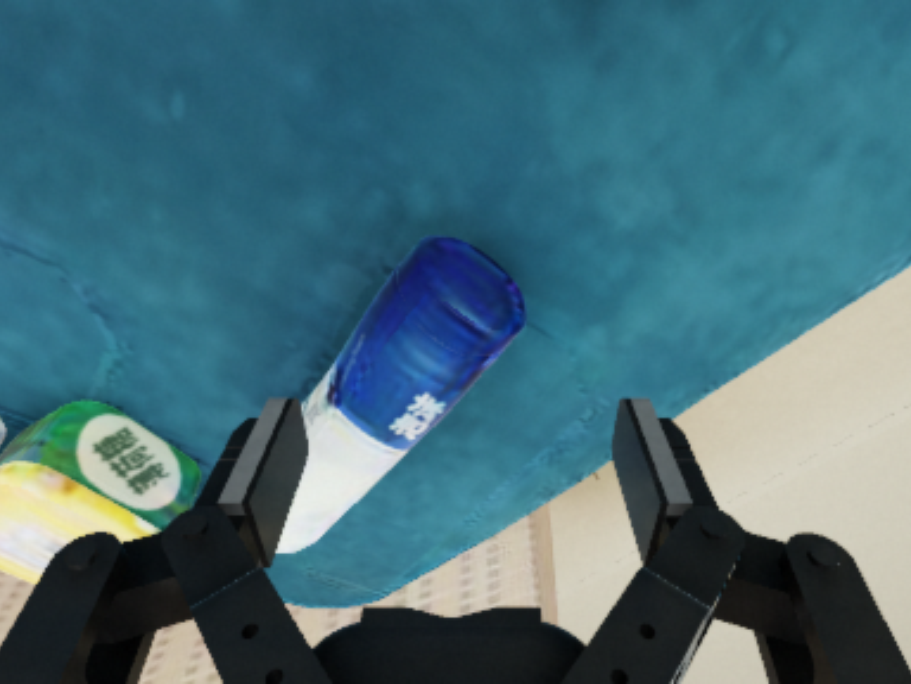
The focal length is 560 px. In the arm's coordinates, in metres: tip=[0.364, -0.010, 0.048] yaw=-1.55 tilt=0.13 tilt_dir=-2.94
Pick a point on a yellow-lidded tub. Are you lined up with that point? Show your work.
Yellow-lidded tub: at (86, 454)
Where the gripper would land: (459, 330)
Gap right in the picture ≈ -0.169 m
Gap up in the picture ≈ -0.085 m
Picture right, in the arm's axes = (cos(yaw), sin(yaw)) = (cos(-1.55), sin(-1.55)) = (0.021, -1.000)
Picture up, in the arm's axes = (-sin(yaw), cos(yaw)) = (1.000, 0.021)
Move = gap right × picture right + gap up × picture up = -0.169 × (0.021, -1.000) + (-0.085) × (1.000, 0.021) = (-0.089, 0.167) m
Target = tip + move = (0.364, -0.010) + (-0.089, 0.167) = (0.275, 0.157) m
Distance to move = √((-0.089)² + 0.167²) = 0.189 m
Lined up (within 0.02 m)? 0.189 ≥ 0.02, so no
